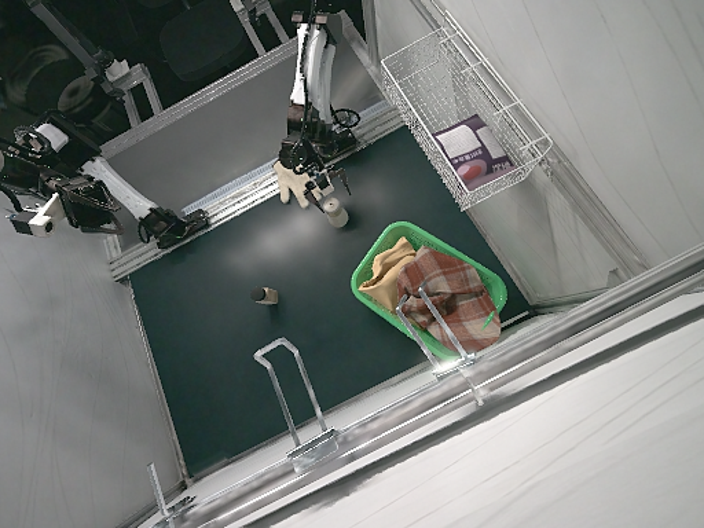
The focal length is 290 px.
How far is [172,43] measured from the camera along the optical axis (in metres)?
1.699

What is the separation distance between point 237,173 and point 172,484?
103.2 cm

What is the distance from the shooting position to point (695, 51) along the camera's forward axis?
303 millimetres

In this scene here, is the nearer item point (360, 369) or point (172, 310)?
point (360, 369)

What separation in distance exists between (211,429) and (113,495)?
24.5 cm

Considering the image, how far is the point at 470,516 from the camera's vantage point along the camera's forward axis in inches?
7.03

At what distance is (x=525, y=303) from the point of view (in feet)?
2.772

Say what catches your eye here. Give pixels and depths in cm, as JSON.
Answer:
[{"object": "tan cloth", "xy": [404, 253], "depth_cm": 87.7}]

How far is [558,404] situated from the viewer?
0.855ft

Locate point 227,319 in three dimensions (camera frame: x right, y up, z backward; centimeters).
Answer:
(-41.2, -18.4, -97.5)

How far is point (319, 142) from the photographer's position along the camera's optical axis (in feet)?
2.998

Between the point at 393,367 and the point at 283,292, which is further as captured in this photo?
the point at 283,292

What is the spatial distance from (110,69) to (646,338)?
1780 mm

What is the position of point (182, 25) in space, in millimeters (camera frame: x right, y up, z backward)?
(-992, 1394, -1720)

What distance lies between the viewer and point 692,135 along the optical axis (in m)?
0.337

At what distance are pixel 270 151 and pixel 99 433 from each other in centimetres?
99.0

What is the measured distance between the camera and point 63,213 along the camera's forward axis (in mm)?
590
